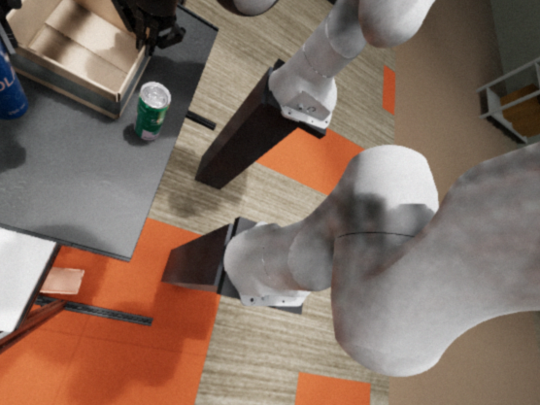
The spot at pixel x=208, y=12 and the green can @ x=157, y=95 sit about 154.7 cm from each other.
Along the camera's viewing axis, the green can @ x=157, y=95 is 46.1 cm out.
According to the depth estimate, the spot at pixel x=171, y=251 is 117.3 cm from the camera.
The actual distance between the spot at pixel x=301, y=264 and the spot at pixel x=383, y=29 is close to 41.3 cm.
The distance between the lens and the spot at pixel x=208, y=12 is 163.5 cm.
